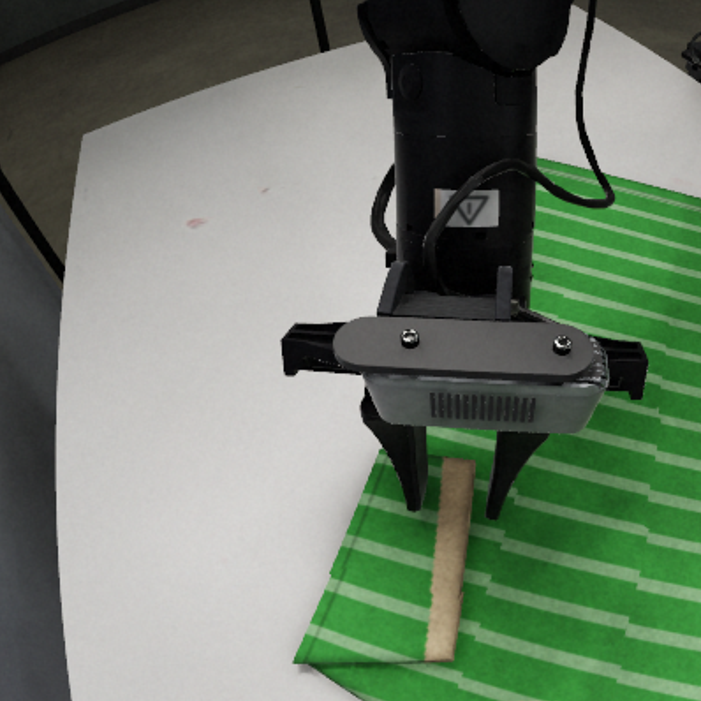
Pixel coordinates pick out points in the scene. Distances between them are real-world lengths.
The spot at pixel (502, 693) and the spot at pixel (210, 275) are 36.2 cm apart.
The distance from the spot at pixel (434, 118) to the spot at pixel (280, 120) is 44.6 cm.
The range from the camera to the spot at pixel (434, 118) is 19.4 cm.
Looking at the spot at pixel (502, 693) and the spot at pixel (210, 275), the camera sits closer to the spot at pixel (502, 693).
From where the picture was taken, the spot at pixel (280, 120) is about 59.6 cm away.
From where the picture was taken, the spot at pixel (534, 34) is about 17.9 cm away.
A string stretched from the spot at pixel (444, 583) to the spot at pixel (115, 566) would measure 19.2 cm.
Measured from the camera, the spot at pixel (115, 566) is 32.3 cm away.
